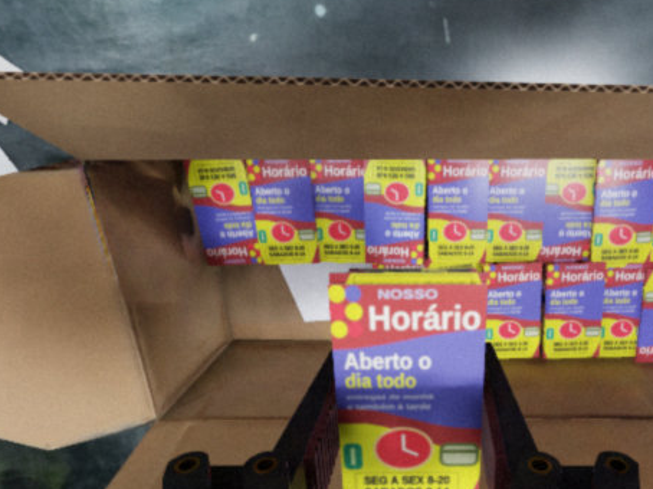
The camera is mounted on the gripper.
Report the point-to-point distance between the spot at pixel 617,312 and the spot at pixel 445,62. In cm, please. ~26.2cm
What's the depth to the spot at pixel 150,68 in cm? I'd estimate 45.0cm.
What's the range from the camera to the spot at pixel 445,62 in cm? The depth is 38.8cm.
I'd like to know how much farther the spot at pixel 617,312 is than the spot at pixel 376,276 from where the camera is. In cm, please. That's about 20.9cm.
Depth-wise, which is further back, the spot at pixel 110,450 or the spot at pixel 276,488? The spot at pixel 110,450, it's more distant.
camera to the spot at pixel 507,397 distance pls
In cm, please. 13.9cm.
